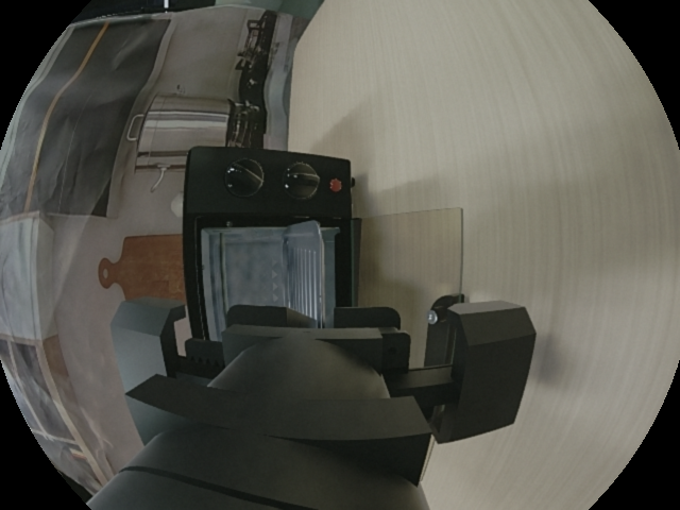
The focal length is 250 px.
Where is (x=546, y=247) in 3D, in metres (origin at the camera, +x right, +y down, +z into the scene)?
(0.123, -0.005, 0.109)

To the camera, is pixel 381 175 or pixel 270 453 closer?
pixel 270 453

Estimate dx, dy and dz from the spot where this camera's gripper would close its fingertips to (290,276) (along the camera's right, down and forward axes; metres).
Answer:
(-0.041, -0.028, 0.087)

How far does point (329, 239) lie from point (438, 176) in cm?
16.0

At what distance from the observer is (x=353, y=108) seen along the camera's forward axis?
0.29m

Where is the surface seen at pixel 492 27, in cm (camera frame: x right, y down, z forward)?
(11.8, -17.6, 10.3)

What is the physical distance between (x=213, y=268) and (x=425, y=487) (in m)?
0.42

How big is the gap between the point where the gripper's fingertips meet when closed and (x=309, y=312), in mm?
25

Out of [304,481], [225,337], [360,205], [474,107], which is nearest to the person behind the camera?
[304,481]

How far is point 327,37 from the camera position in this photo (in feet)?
1.13

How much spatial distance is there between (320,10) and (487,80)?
0.54m

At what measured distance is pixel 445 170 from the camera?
17.5 centimetres

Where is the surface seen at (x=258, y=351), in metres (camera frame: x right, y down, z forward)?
(-0.021, 0.025, 0.058)

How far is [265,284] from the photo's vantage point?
1.336 feet

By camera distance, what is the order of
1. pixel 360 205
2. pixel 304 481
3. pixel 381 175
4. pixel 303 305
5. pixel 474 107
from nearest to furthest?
1. pixel 304 481
2. pixel 474 107
3. pixel 303 305
4. pixel 381 175
5. pixel 360 205

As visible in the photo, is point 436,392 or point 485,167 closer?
point 436,392

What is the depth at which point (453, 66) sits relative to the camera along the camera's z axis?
0.15 metres

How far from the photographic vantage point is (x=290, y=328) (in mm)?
74

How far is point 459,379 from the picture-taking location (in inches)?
2.85

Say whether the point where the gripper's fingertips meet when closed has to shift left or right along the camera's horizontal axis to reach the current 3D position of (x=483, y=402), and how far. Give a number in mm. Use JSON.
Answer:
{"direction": "right", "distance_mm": 66}

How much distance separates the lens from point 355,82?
0.28 meters

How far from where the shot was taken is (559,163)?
9.5 centimetres

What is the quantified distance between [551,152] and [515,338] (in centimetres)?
11.4

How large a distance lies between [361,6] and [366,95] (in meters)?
0.19

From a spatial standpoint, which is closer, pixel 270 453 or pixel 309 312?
pixel 270 453

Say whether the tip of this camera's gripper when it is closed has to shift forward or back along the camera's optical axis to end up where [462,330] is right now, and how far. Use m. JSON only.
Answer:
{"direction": "back", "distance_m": 0.095}
